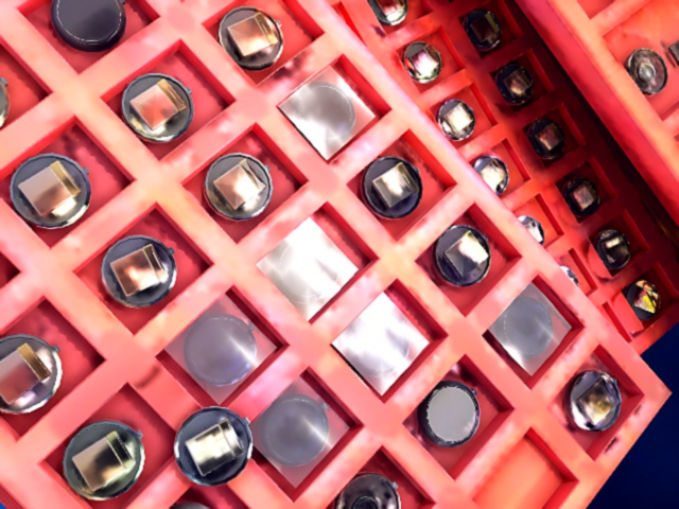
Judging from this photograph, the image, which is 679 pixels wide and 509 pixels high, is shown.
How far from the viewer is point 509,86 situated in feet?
2.408

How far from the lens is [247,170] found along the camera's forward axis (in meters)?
0.435

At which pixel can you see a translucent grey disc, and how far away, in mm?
[518,327], 480 mm

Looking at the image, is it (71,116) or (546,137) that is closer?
(71,116)

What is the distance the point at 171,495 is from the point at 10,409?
102 millimetres

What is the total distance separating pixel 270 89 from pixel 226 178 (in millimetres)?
67

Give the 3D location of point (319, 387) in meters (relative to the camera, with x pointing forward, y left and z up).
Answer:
(0.443, 0.013, -0.086)

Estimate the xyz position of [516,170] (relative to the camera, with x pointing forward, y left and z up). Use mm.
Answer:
(738, -191, 91)

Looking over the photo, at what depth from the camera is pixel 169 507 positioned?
0.392m

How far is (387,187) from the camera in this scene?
463 mm

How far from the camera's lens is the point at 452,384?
1.514ft

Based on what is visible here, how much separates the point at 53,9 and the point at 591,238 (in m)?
0.582

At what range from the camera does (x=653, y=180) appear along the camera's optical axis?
615mm

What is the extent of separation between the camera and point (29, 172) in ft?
1.319

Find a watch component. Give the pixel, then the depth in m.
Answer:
(47, 181), 0.398 m

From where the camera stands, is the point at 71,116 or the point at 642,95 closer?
the point at 71,116

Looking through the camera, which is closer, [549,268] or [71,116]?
[71,116]

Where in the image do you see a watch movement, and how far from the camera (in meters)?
(211,442), 0.392 meters

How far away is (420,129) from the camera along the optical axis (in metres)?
0.475

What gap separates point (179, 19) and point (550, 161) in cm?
46.4
